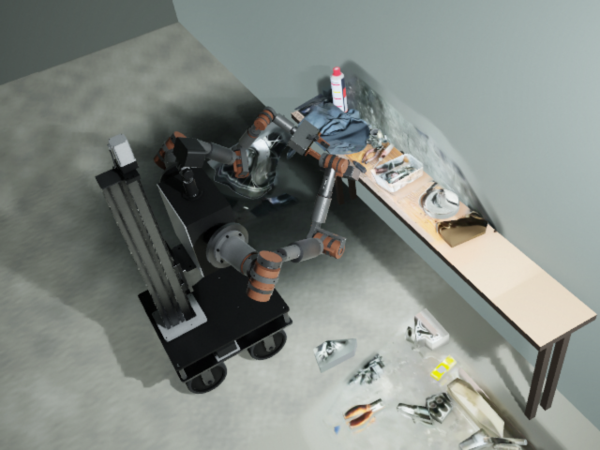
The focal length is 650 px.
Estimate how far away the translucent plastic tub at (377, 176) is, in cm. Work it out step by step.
Actual span ≈ 21.3 cm
Edge pixels: (376, 183), (420, 162)
Span in the image = √((420 − 376)² + (183 − 162)²) = 49 px
Depth = focal length × actual span / span in the image = 650 × 21.3 / 49 = 282.6 cm
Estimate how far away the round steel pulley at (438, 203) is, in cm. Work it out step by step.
Actual span ≈ 14.5 cm
Edge pixels: (423, 203), (459, 203)
Span in the image = 459 − 423 = 36 px
Depth = focal length × actual span / span in the image = 650 × 14.5 / 36 = 261.8 cm
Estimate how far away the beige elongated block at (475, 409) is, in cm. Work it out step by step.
Actual span ≈ 9.2 cm
Edge pixels: (468, 416), (485, 401)
Span in the image = √((485 − 468)² + (416 − 401)²) = 23 px
Depth = focal length × actual span / span in the image = 650 × 9.2 / 23 = 260.0 cm
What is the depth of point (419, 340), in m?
2.88
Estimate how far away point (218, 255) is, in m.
2.28
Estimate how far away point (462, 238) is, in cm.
252.8
